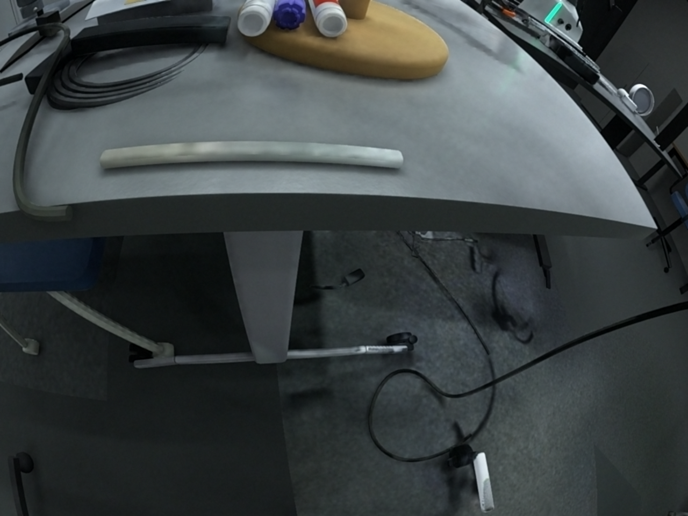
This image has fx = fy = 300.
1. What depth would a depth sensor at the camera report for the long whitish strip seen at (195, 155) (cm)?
About 9.8cm
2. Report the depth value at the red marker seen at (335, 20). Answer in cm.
About 13.8cm
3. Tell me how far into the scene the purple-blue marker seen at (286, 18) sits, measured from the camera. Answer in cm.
About 13.3cm
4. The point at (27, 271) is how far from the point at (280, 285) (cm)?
About 43.9cm
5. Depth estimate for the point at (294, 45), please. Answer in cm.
About 14.1cm
